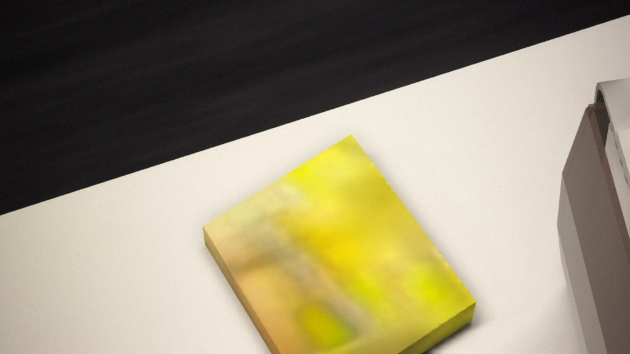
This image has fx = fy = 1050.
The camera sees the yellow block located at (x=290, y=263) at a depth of 422 millimetres.
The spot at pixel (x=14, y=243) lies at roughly 459 millimetres from the camera.
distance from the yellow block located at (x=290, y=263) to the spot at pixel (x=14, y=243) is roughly 126 millimetres
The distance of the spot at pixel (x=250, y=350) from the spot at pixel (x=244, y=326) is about 11 millimetres.
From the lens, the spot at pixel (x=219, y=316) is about 429 millimetres away.
